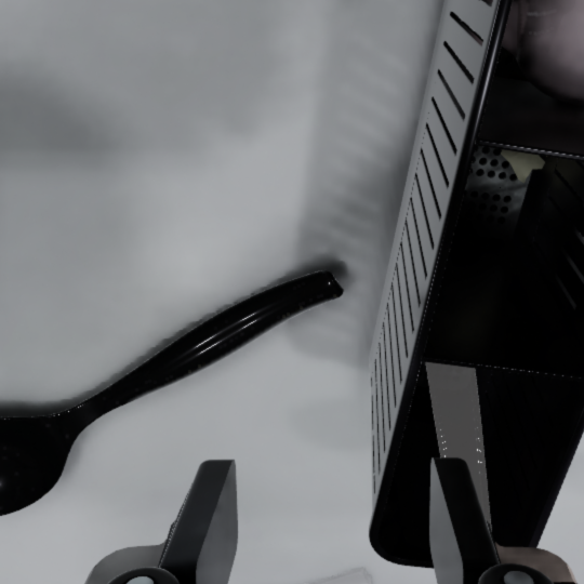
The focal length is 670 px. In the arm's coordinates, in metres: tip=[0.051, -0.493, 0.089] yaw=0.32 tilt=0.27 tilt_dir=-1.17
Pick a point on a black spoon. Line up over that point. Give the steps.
Black spoon: at (40, 450)
Going straight down, the gripper lands at: (332, 196)
Gap right in the image: about -0.159 m
Gap up in the image: about -0.144 m
Image right, in the arm's axes = (cos(yaw), sin(yaw)) = (cos(0.32), sin(0.32)) = (0.949, 0.315)
Image up, in the arm's axes = (-sin(yaw), cos(yaw)) = (-0.315, 0.949)
Move = gap right * image right + gap up * image up = -0.159 * (0.949, 0.315) + (-0.144) * (-0.315, 0.949) = (-0.106, -0.187) m
Target = tip + move = (0.051, -0.493) + (-0.106, -0.187) = (-0.055, -0.680) m
Distance to move = sqrt((-0.106)^2 + (-0.187)^2) = 0.215 m
Lined up to begin with (within 0.02 m)? 0.215 >= 0.02, so no
